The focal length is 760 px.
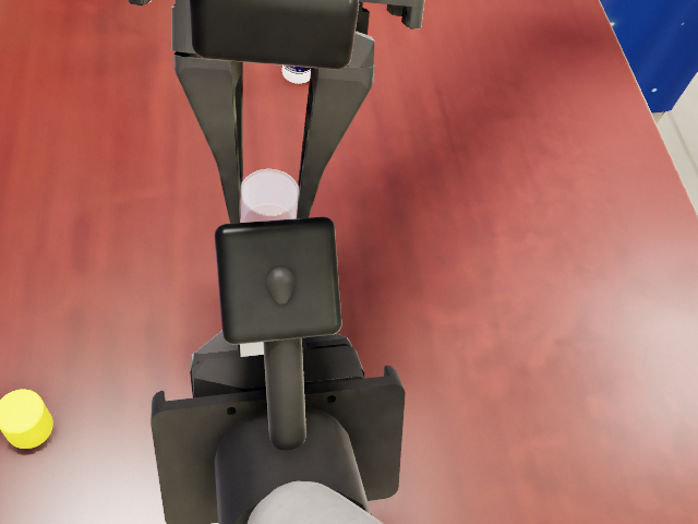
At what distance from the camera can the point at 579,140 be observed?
1.951 feet

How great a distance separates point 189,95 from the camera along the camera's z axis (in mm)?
270

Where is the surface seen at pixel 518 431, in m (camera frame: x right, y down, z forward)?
(0.102, 0.102, 0.456)

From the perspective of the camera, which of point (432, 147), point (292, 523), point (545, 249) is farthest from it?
point (432, 147)

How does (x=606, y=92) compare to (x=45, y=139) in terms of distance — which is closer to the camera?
(x=45, y=139)

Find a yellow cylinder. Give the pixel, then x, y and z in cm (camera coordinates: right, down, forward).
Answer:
(21, 427), at (-17.3, 8.7, 40.0)

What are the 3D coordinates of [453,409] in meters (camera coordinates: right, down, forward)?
(0.063, 0.090, 0.459)

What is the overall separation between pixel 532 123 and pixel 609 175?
72mm

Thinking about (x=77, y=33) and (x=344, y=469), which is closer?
(x=344, y=469)

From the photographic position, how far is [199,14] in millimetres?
187

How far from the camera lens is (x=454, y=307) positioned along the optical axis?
0.498 meters

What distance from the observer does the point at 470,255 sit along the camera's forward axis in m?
0.522

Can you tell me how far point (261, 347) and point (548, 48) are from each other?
413mm

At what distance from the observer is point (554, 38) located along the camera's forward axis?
658 millimetres

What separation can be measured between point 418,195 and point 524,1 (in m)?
0.255

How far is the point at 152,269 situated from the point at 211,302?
4.6 cm

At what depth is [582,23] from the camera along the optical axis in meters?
0.674

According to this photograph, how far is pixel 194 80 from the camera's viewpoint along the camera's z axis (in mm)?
266
